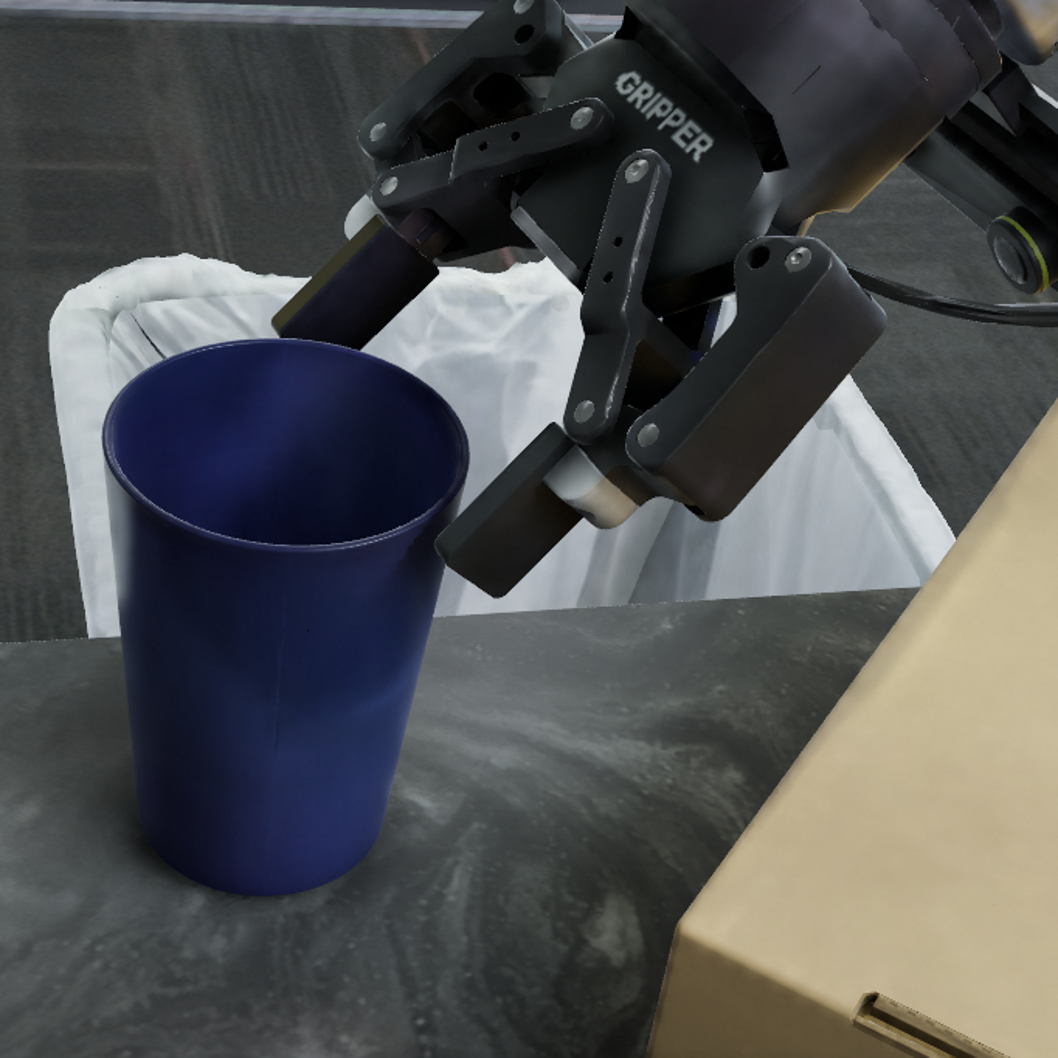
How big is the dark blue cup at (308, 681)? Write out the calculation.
Physical span ≈ 13.4 cm
Edge pixels: (274, 338), (328, 882)
Apparent span = √((328 − 274)² + (882 − 338)²) = 547 px
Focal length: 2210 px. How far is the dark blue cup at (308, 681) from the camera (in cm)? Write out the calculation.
Distance = focal length × physical span / apparent span = 2210 × 13.4 / 547 = 54.1 cm
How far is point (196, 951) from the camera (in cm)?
52.5
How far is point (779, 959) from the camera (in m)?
0.45
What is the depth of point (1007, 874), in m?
0.48
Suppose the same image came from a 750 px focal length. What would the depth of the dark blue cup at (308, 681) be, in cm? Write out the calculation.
Distance = focal length × physical span / apparent span = 750 × 13.4 / 547 = 18.4 cm
